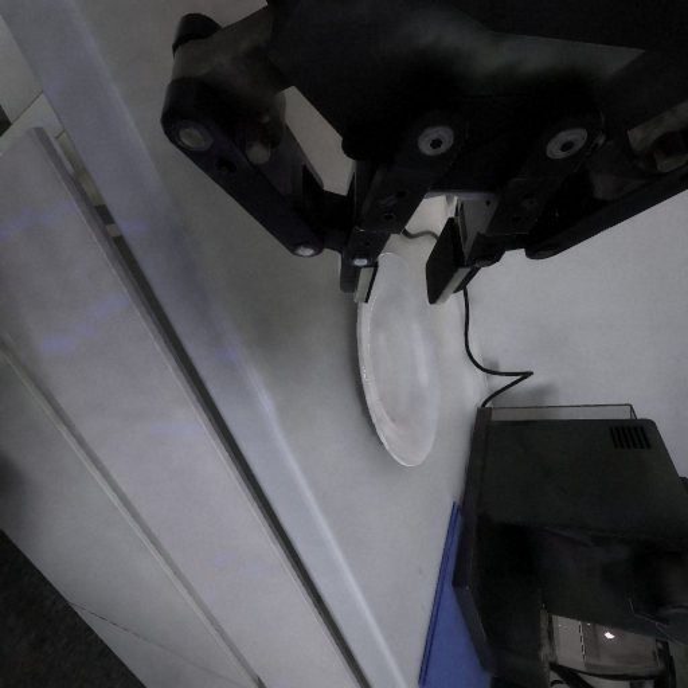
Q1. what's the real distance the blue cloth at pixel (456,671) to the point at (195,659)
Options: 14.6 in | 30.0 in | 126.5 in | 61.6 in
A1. 14.6 in

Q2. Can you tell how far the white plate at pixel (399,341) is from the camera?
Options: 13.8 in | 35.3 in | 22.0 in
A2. 13.8 in

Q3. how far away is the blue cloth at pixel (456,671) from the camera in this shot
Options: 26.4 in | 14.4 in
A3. 14.4 in

